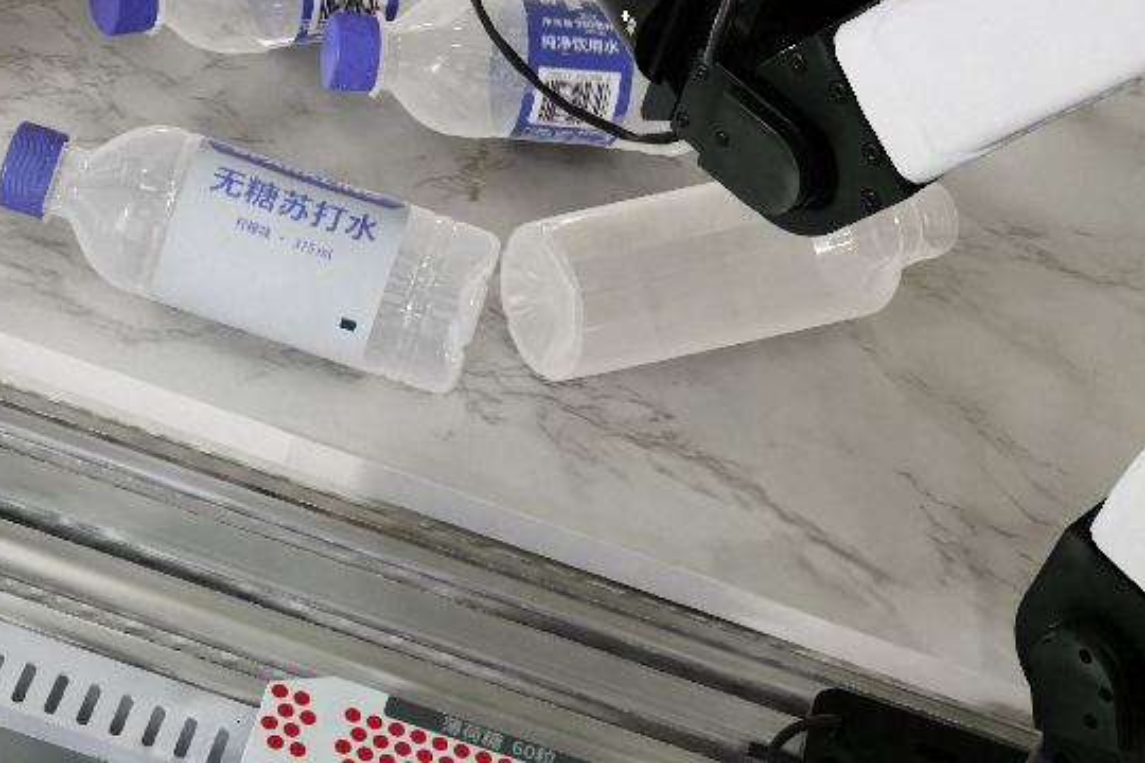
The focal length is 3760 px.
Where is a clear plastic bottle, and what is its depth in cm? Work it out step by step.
Position in the image: (355, 263)
Edge pixels: (42, 173), (478, 317)
Span in the image = √((478 - 42)² + (317 - 173)²) = 459 px
Actual span ≈ 16.1 cm
Distance = focal length · actual span / span in the image = 3760 · 16.1 / 459 = 131.9 cm
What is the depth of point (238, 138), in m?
1.412
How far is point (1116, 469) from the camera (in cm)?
141.1
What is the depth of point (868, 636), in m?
1.319
